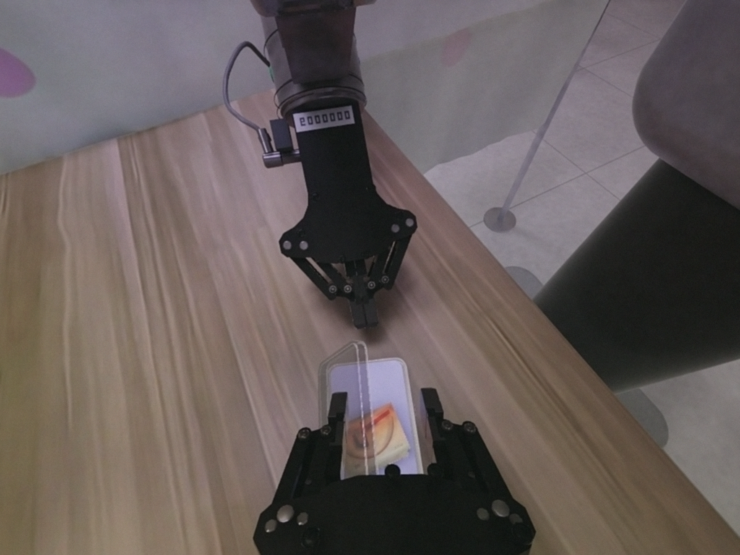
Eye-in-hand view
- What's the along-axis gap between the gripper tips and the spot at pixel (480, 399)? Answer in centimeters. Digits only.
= 4.0
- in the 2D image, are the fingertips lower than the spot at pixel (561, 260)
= yes
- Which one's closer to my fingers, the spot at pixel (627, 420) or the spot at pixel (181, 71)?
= spot at pixel (627, 420)
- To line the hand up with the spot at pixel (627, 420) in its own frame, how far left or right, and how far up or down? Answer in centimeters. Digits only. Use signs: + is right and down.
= 16.5, 4.0
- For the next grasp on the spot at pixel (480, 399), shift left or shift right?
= right
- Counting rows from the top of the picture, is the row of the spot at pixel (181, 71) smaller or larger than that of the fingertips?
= smaller
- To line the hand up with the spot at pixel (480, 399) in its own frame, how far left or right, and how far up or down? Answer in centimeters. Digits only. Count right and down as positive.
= 7.0, 3.4
